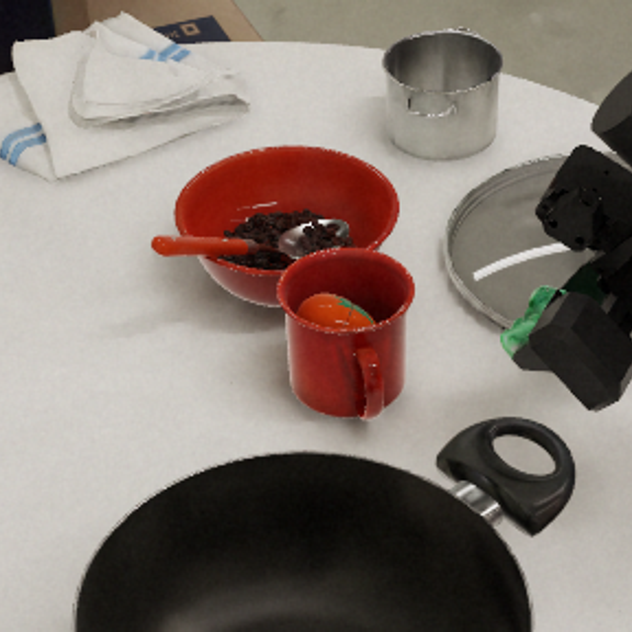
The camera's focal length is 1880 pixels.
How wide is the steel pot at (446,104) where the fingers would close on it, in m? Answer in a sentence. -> The steel pot at (446,104) measures 0.09 m across.
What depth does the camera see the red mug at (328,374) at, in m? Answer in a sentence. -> Looking through the camera, the red mug at (328,374) is about 1.24 m away.
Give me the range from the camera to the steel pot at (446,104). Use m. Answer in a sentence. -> The steel pot at (446,104) has a depth from the camera of 1.46 m.
